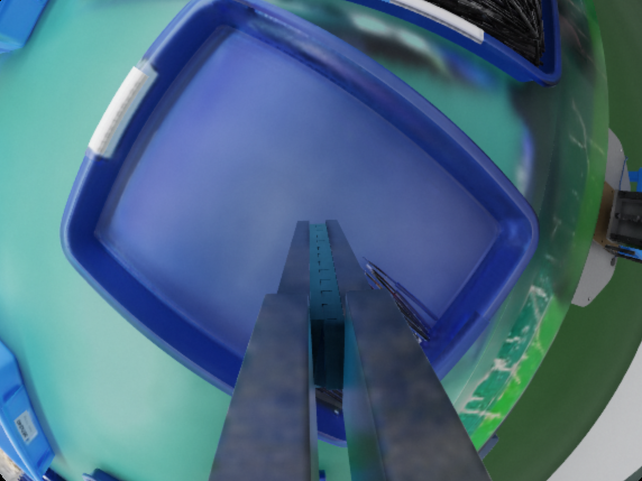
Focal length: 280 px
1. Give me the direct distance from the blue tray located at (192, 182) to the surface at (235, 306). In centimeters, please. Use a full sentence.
The 3D distance between the blue tray located at (192, 182) and the surface at (235, 306) comes to 6.7 cm.
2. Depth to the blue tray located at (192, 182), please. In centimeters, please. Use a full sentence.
The distance between the lens and the blue tray located at (192, 182) is 12.5 cm.
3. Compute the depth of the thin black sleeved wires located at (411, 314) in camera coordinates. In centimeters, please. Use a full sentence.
The thin black sleeved wires located at (411, 314) are at a depth of 13.6 cm.
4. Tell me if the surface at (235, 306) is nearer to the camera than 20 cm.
yes
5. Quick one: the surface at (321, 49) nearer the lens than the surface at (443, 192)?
yes
